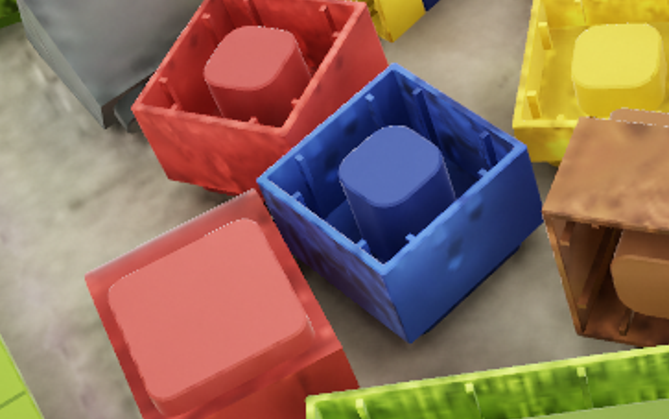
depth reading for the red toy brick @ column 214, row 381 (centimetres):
26.9
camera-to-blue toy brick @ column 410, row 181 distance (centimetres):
28.3
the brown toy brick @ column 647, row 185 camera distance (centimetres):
25.9
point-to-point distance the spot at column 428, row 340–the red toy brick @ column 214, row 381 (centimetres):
4.1
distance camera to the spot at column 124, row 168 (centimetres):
33.4
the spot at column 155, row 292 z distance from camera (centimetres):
28.1
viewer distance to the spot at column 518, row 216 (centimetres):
28.9
